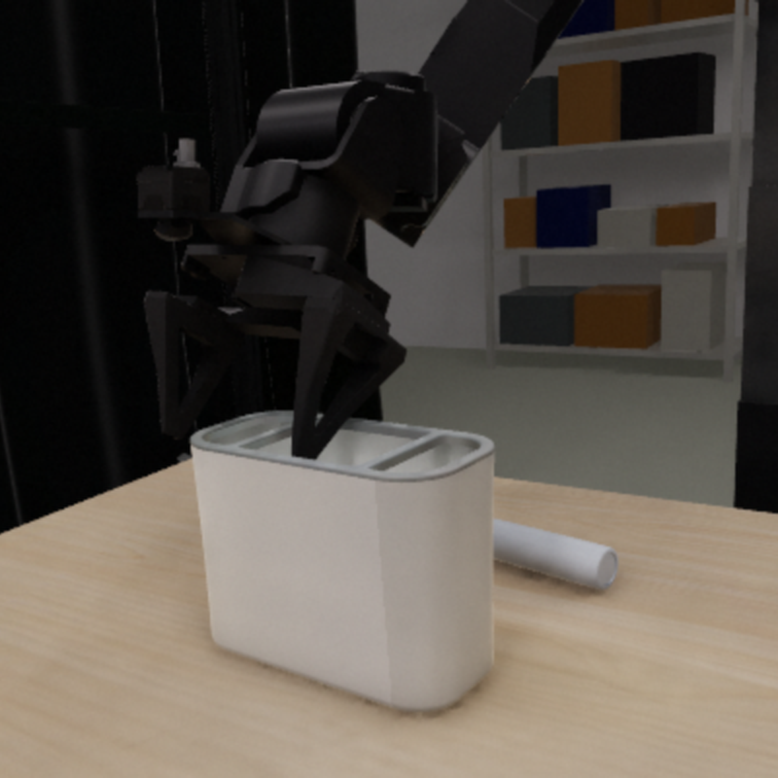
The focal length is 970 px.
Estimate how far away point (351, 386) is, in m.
0.49
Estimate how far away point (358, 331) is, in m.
0.48
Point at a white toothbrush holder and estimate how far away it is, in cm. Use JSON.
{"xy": [376, 520], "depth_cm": 41.5}
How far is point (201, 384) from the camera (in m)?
0.55
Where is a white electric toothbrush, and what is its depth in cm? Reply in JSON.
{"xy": [539, 547], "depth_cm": 56.5}
